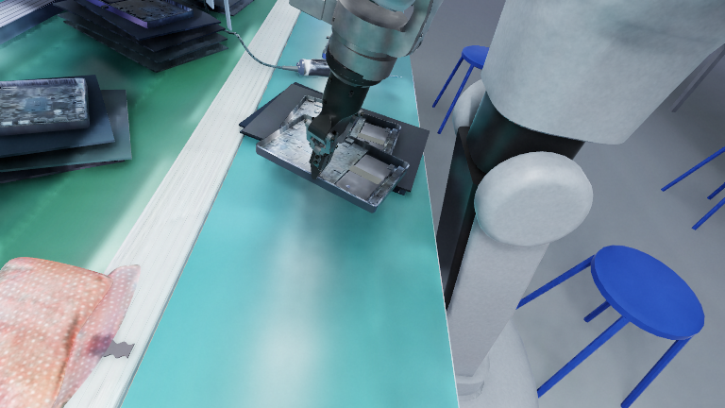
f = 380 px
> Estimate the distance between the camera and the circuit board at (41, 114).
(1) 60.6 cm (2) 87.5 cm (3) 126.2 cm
(1)
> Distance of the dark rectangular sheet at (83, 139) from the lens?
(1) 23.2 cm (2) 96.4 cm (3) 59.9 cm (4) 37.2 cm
(3)
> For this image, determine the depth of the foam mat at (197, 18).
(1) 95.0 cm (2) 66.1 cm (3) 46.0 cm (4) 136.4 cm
(1)
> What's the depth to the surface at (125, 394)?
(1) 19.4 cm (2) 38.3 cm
(2)
